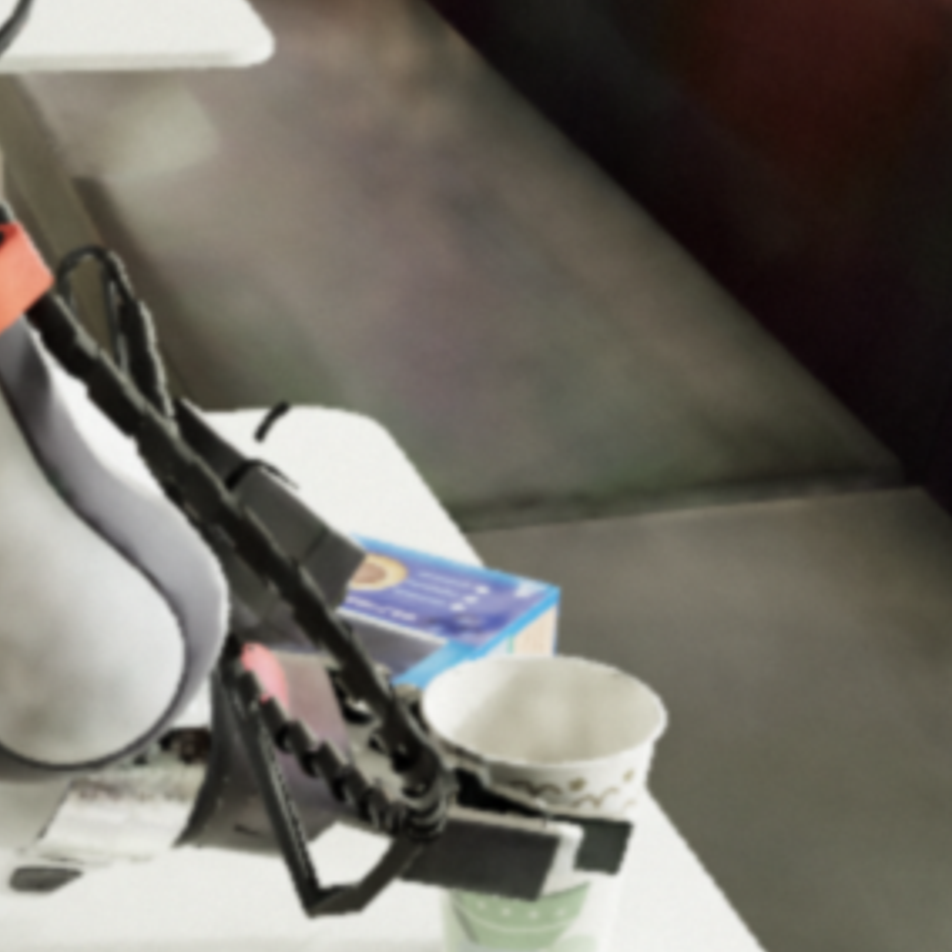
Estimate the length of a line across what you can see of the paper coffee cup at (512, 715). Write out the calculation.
Actual span ≈ 8.8 cm
Edges: (423, 690), (650, 755)
Span in the image = √((650 − 423)² + (755 − 690)²) = 236 px
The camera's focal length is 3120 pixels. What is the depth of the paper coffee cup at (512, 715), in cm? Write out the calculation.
Depth = focal length × actual span ÷ span in the image = 3120 × 8.8 ÷ 236 = 116.3 cm
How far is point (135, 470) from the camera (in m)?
0.912
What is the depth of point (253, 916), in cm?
120.6
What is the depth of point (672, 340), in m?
2.480
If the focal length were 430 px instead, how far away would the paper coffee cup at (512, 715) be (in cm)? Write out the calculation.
Depth = focal length × actual span ÷ span in the image = 430 × 8.8 ÷ 236 = 16.0 cm
